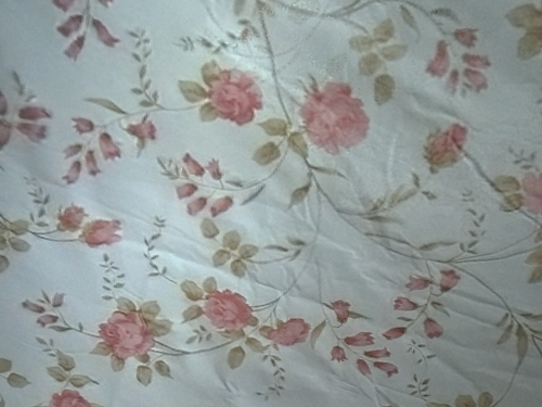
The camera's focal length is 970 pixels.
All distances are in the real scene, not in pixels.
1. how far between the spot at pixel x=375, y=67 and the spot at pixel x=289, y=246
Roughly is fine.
about 19 centimetres
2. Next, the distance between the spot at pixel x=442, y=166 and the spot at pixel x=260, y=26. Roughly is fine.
about 20 centimetres
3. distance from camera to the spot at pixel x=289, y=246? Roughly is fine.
about 91 centimetres
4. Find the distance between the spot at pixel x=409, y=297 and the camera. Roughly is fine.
about 93 centimetres
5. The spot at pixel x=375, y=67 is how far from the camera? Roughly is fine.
about 83 centimetres
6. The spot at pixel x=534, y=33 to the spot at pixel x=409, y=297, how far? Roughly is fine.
about 28 centimetres
